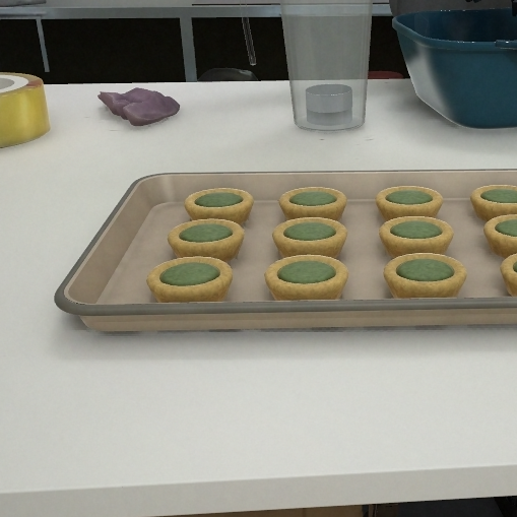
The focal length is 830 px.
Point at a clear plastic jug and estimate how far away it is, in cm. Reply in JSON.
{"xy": [323, 49], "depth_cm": 78.7}
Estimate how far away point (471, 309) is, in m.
0.45
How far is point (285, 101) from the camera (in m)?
0.96
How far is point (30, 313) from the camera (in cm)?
47.8
